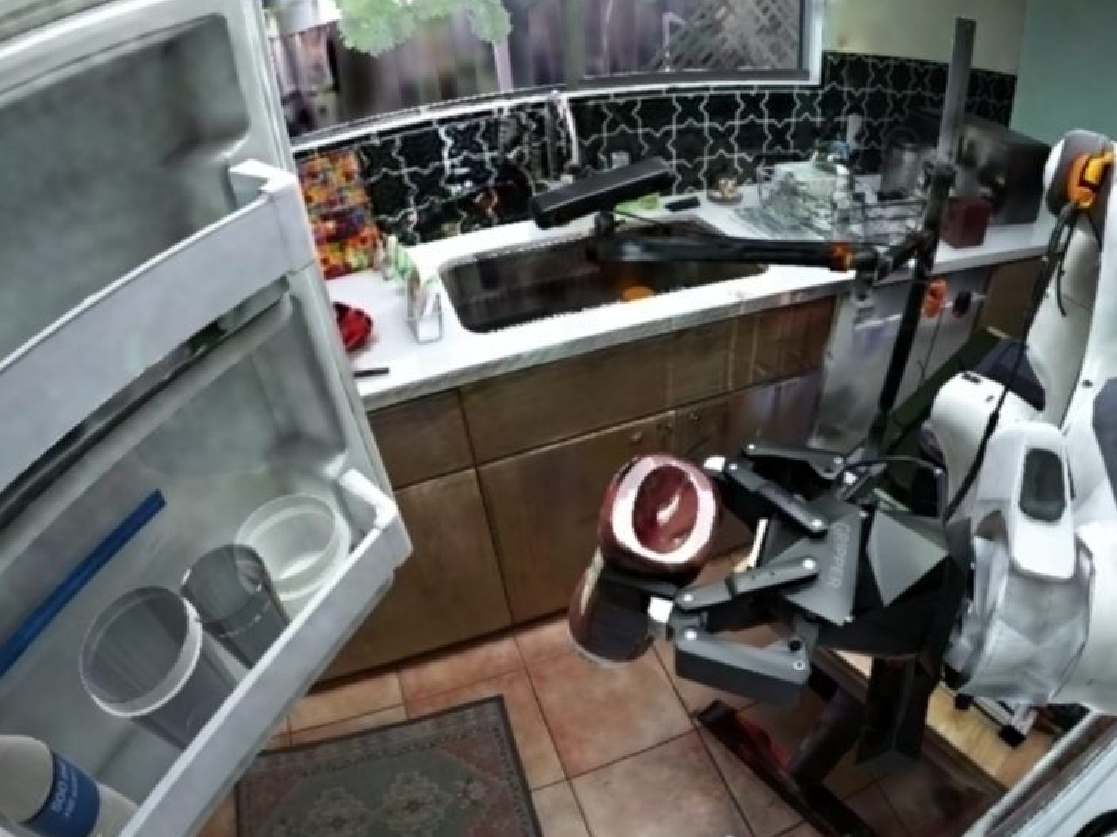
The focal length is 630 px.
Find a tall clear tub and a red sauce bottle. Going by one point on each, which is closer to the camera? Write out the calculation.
Tall clear tub: pixel (133, 638), depth ≈ 34.0 cm
Red sauce bottle: pixel (669, 501), depth ≈ 30.8 cm
Depths: 30.8 < 34.0
Answer: red sauce bottle
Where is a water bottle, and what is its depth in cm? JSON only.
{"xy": [58, 795], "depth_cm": 23.6}
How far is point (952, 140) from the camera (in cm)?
68.9
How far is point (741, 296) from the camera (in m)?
1.26
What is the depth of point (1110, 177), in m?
0.38
